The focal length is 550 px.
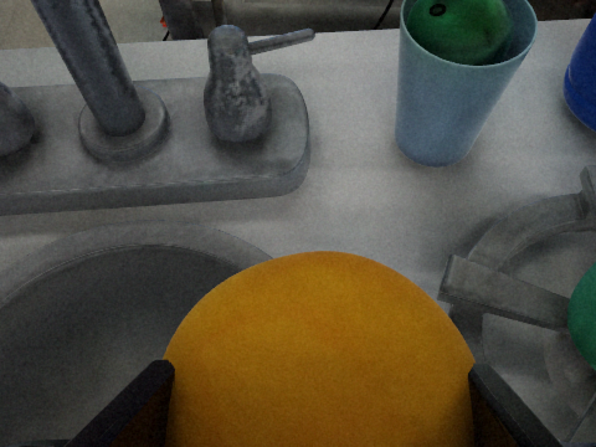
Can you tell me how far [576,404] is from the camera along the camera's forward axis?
190 mm

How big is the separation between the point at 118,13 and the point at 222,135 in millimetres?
1516

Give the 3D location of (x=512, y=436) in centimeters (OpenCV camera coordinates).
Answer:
(2.8, 2.8, 7.0)

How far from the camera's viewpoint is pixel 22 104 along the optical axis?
0.226m

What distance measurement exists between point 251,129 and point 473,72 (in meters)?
0.088

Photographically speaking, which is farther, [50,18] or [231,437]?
[50,18]

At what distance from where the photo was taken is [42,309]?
0.232 m

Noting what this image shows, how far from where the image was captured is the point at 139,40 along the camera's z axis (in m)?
1.502

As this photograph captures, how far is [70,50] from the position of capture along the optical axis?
186 mm

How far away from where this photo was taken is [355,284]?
0.300 ft

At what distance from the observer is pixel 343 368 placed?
8.1 cm

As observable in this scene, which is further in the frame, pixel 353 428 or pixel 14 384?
pixel 14 384

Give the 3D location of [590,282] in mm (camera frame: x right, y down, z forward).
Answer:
(92, 18, 167)

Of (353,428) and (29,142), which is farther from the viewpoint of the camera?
(29,142)

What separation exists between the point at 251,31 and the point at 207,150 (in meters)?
1.373

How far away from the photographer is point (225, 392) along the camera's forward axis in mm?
83
